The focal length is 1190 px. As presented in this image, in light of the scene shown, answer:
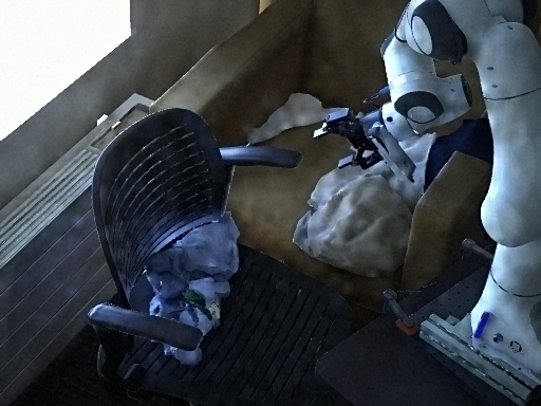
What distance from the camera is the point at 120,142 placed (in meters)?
2.445

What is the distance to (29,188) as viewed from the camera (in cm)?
271.7

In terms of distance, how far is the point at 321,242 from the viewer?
110.24 inches

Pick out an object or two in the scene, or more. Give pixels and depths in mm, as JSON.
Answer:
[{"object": "black chair", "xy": [225, 382], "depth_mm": 2543}, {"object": "white cloth", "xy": [293, 108], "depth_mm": 3215}, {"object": "crumpled clothes", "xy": [376, 227], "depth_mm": 2791}]

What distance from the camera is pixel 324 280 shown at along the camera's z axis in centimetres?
294.1

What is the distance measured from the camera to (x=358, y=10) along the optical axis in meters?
3.148

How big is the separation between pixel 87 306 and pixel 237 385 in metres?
0.586

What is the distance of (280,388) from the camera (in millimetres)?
2529

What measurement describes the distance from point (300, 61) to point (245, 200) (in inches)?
20.25

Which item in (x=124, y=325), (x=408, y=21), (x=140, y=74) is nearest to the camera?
(x=408, y=21)

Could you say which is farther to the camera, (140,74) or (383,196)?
(140,74)

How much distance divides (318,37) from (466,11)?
131.9cm

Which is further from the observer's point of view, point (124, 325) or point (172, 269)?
point (172, 269)

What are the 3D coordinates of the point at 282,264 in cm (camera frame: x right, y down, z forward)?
(2.8, 14.4, 278.3)

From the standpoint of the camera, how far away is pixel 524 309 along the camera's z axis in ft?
6.994

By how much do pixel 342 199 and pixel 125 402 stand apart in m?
0.792

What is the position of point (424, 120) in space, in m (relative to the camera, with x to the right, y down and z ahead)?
(0.308, -0.166, 2.393)

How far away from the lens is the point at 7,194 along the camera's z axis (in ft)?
8.998
